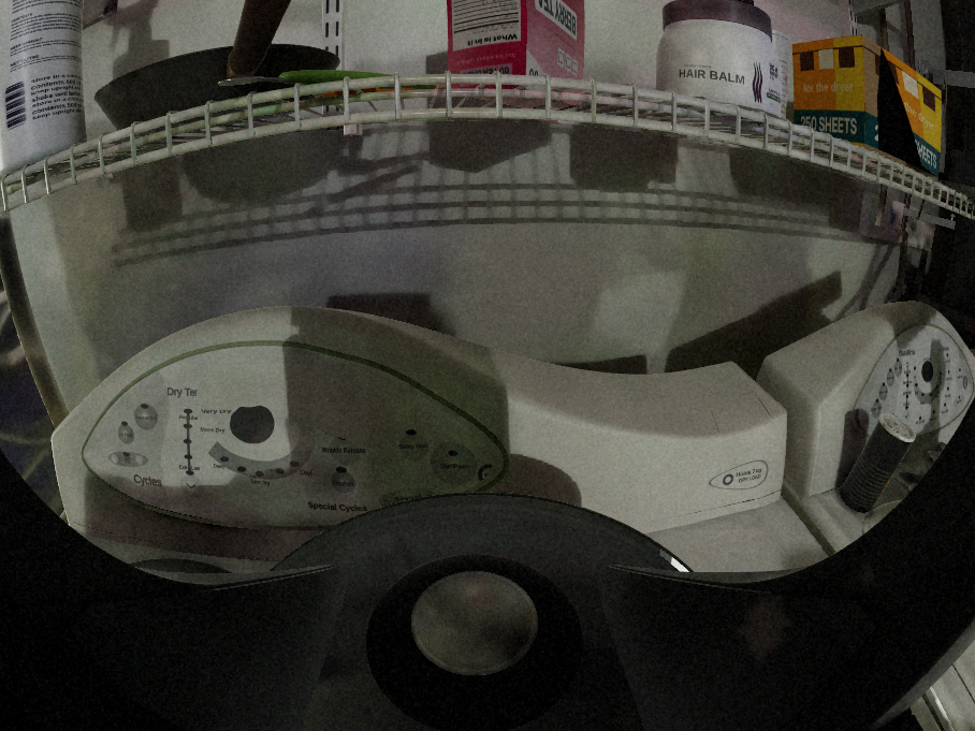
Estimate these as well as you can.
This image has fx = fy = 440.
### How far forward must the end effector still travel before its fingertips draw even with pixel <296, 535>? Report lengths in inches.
The forward offset of pixel <296, 535> from the gripper's fingertips along the gripper's pointing direction is 6 inches.

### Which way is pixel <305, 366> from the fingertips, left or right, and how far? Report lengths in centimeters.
To line the gripper up with pixel <305, 366>, it needs to move 11 centimeters to the left.

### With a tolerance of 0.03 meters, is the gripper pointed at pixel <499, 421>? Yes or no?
no

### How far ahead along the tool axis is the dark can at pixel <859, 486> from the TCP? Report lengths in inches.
For the fingertips to be even with the dark can at pixel <859, 486>, the arm must advance 5 inches.

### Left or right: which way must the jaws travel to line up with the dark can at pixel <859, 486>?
The dark can at pixel <859, 486> lies to the gripper's right.

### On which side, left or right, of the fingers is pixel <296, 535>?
Compared with the jaws, pixel <296, 535> is off to the left.

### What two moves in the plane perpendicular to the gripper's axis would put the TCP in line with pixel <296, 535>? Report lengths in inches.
The alignment correction needed for pixel <296, 535> in the gripper's frame is 5 inches to the left and 5 inches down.

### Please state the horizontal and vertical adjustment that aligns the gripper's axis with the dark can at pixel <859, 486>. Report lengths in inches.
The in-plane displacement from the gripper axis to the dark can at pixel <859, 486> amounts to 14 inches to the right and 4 inches down.

